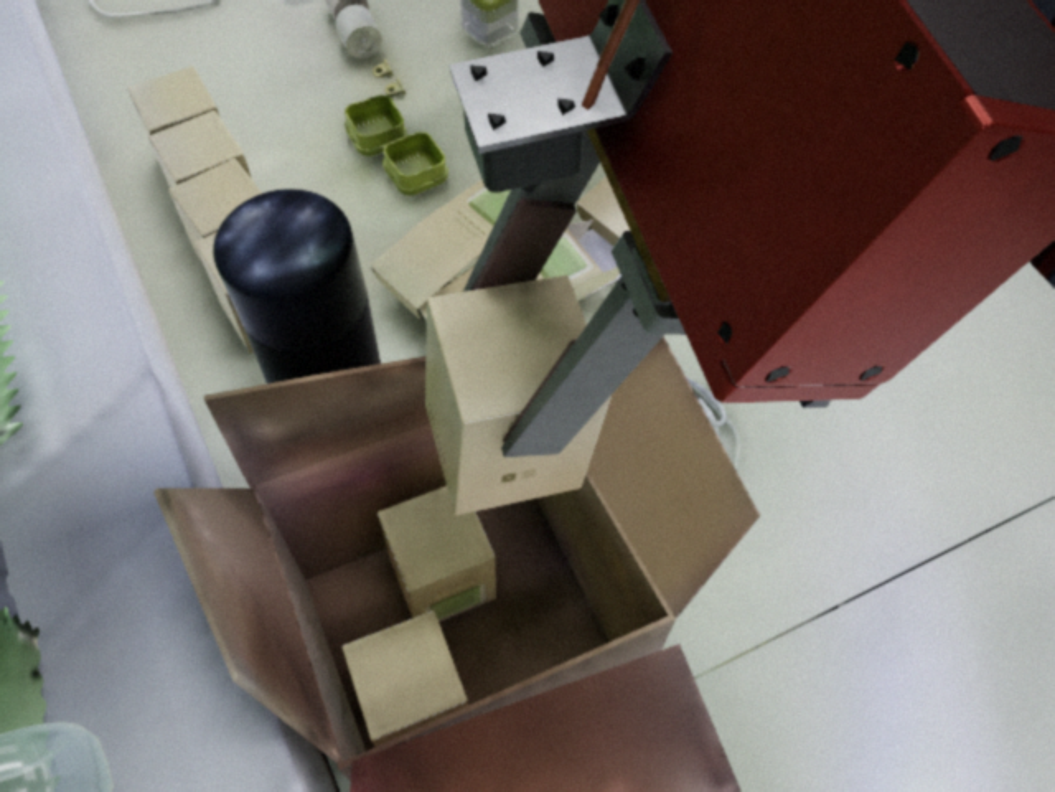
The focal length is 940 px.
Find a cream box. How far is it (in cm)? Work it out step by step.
Position in the image: (424, 528)
Endpoints: (395, 571), (485, 537)
Apparent size = sqrt((485 - 395)^2 + (571 - 537)^2) = 96 px
True size ≈ 5.0 cm
Depth = focal length * true size / apparent size = 940 * 5.0 / 96 = 49.0 cm
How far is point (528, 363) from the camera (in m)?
0.298
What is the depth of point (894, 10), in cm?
14.7
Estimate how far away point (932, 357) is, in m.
0.654
